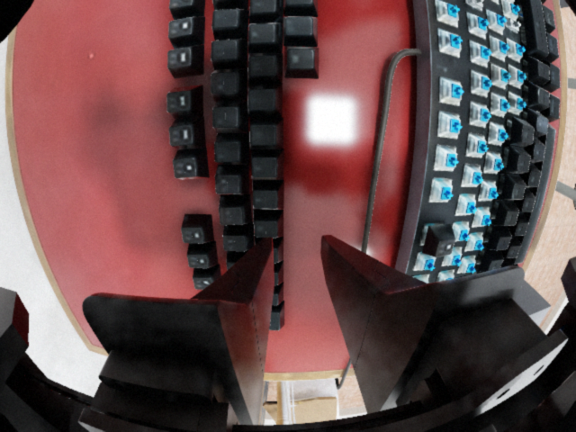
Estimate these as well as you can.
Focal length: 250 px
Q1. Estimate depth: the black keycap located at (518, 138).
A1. 10.4 centimeters

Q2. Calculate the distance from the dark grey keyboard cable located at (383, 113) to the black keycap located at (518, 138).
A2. 9.3 centimeters

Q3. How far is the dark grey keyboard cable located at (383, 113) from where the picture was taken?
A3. 12.3 centimeters

